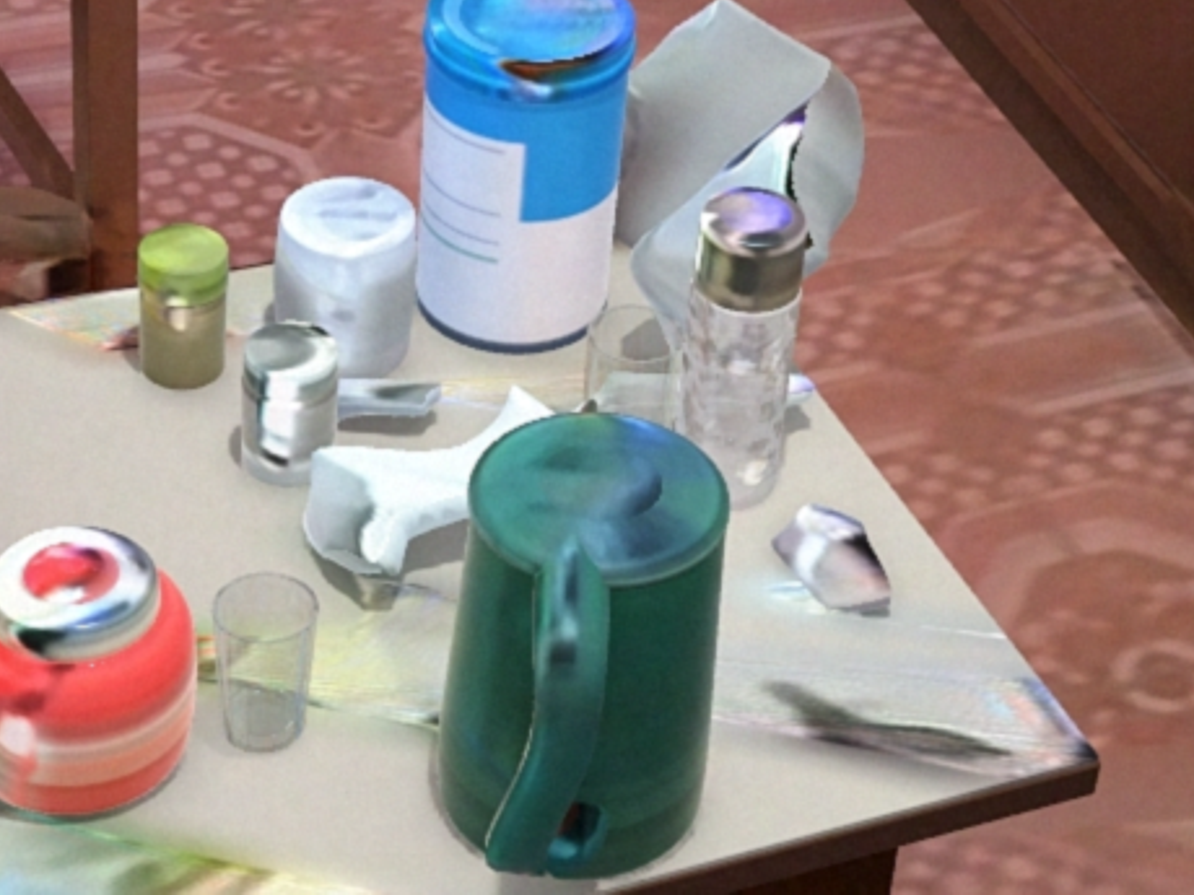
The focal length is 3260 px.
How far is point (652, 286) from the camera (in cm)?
206.1
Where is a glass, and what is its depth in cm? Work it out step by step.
Pixel: (247, 616)
Edge pixels: (266, 571), (266, 752)
Size in the image = 752 - 571 = 181 px
Actual size ≈ 10.0 cm
Distance = focal length * actual size / size in the image = 3260 * 10.0 / 181 = 180.1 cm
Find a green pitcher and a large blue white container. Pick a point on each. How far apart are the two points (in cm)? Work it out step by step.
Green pitcher: at (577, 758), depth ≈ 161.2 cm
Large blue white container: at (533, 291), depth ≈ 209.1 cm
Difference in the image plane ≈ 21.9 cm
Depth difference = 209.1 - 161.2 = 47.9 cm
Total distance = sqrt(difference in the image plane^2 + depth difference^2) = sqrt(21.9^2 + 47.9^2) = 52.7 cm
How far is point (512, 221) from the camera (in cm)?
205.7
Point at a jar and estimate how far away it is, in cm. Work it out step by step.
Pixel: (302, 382)
Edge pixels: (290, 322), (290, 487)
Size in the image = 487 - 322 = 165 px
Actual size ≈ 10.1 cm
Distance = focal length * actual size / size in the image = 3260 * 10.1 / 165 = 199.6 cm
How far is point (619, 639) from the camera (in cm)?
164.9
